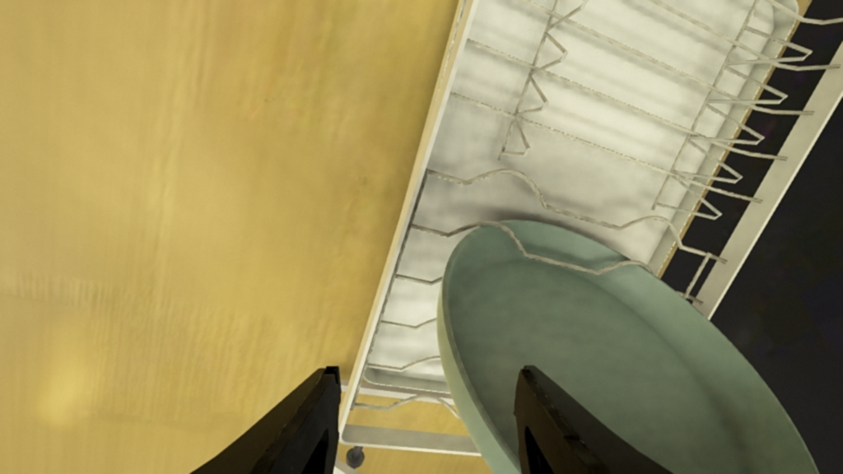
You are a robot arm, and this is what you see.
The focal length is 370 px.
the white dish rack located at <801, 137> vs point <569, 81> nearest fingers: Point <569, 81>
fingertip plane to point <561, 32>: 209 millimetres
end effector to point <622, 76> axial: 217 millimetres
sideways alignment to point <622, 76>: 137 millimetres to the right
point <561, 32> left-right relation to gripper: Right
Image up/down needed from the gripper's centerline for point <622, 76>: Up
